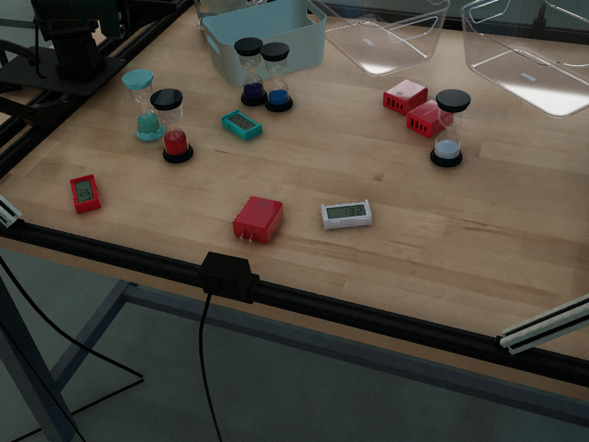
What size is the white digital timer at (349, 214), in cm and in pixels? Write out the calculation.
Physical size ≈ 6.4 cm
Edges: (322, 217), (370, 212)
Apparent size = √((370 - 322)² + (217 - 212)²) = 48 px
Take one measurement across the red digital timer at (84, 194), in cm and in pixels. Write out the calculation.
Physical size ≈ 3.5 cm
Edges: (73, 197), (97, 191)
Apparent size = √((97 - 73)² + (197 - 191)²) = 25 px
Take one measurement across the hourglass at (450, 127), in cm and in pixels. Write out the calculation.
Physical size ≈ 11.1 cm
Edges: (446, 167), (454, 89)
Apparent size = √((454 - 446)² + (167 - 89)²) = 78 px
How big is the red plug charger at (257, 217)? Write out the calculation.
Physical size ≈ 6.1 cm
Edges: (246, 238), (269, 199)
Apparent size = √((269 - 246)² + (238 - 199)²) = 45 px
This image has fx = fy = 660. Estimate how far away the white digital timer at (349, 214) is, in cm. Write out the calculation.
Distance = focal length × physical size / apparent size = 660 × 6.4 / 48 = 88.0 cm
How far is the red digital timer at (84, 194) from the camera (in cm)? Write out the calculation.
Distance = focal length × physical size / apparent size = 660 × 3.5 / 25 = 92.4 cm
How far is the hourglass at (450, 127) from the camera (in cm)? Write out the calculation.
Distance = focal length × physical size / apparent size = 660 × 11.1 / 78 = 93.9 cm
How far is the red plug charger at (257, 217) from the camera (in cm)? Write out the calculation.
Distance = focal length × physical size / apparent size = 660 × 6.1 / 45 = 89.5 cm
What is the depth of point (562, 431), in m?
1.459
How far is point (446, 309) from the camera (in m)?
0.753
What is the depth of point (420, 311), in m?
0.753
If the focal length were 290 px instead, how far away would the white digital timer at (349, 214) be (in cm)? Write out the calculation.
Distance = focal length × physical size / apparent size = 290 × 6.4 / 48 = 38.7 cm
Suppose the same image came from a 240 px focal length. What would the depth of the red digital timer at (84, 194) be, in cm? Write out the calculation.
Distance = focal length × physical size / apparent size = 240 × 3.5 / 25 = 33.6 cm
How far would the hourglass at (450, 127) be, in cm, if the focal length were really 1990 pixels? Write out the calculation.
Distance = focal length × physical size / apparent size = 1990 × 11.1 / 78 = 283.2 cm
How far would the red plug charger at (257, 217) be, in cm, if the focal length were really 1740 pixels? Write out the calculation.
Distance = focal length × physical size / apparent size = 1740 × 6.1 / 45 = 235.9 cm
